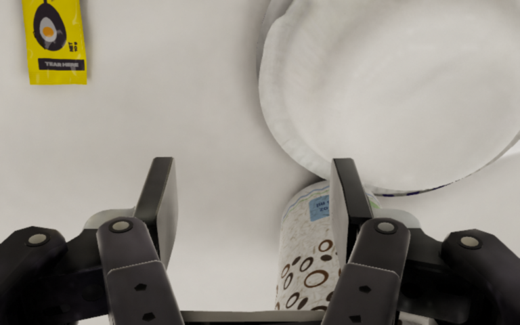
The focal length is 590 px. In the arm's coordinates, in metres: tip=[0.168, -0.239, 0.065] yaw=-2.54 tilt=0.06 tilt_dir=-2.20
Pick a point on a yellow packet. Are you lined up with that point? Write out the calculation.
Yellow packet: pixel (63, 18)
Where the gripper would land: (244, 63)
Offset right in the image ≈ -0.086 m
Offset up in the image ≈ 0.025 m
Image right, in the arm's axes = (cos(yaw), sin(yaw)) = (cos(-2.54), sin(-2.54)) = (-0.824, -0.566)
Image up, in the arm's axes = (-sin(yaw), cos(yaw)) = (0.566, -0.824)
Move = offset right × image right + offset up × image up = -0.086 × (-0.824, -0.566) + 0.025 × (0.566, -0.824) = (0.085, 0.028) m
Target = tip + move = (0.168, -0.239) + (0.085, 0.028) = (0.253, -0.211) m
Distance to move = √(0.085² + 0.028²) = 0.089 m
Lined up (within 0.02 m)? 0.089 ≥ 0.02, so no
